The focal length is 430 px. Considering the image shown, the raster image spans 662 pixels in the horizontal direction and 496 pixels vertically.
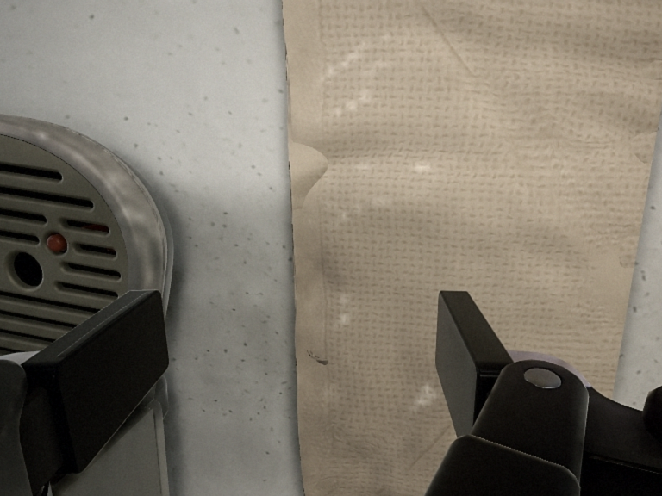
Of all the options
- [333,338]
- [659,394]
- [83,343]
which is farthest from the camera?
[333,338]

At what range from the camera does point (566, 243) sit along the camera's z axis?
0.656ft

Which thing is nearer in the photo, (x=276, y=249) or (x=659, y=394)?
(x=659, y=394)

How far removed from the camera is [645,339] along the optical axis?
21.1cm

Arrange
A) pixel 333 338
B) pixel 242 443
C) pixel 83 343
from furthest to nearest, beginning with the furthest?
pixel 242 443
pixel 333 338
pixel 83 343

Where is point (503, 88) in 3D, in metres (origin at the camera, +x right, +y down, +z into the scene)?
(0.078, -0.072, 0.188)

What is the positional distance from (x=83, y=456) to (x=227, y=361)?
0.195m

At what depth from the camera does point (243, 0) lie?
0.700 ft

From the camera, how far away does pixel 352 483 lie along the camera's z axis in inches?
10.36

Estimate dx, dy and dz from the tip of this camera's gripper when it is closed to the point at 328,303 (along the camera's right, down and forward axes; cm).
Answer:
(0.6, 1.3, 12.3)

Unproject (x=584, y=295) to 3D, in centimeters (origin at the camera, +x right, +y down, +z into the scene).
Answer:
(12.7, 2.4, 20.6)

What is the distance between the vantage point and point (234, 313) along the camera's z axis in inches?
10.21

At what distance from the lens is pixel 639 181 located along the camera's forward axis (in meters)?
0.189

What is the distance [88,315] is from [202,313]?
59 millimetres

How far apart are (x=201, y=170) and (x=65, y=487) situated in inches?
6.31

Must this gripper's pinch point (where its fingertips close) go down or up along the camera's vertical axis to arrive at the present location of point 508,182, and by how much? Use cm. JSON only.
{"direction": "up", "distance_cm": 4.9}

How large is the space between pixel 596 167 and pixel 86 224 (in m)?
0.275

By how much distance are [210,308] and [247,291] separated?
27mm

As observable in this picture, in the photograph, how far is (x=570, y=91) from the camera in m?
0.184

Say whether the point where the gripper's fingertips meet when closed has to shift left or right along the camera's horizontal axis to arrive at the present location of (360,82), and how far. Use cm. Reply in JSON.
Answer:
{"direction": "right", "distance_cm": 2.1}

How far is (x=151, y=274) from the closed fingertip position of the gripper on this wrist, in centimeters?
13.3

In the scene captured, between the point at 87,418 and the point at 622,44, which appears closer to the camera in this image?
the point at 87,418

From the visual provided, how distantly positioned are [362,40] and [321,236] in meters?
0.097

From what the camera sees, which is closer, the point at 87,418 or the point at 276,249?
the point at 87,418

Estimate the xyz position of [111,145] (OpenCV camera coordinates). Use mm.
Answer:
(-122, -58, 249)

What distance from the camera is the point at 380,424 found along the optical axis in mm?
246

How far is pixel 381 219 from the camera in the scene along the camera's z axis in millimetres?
215
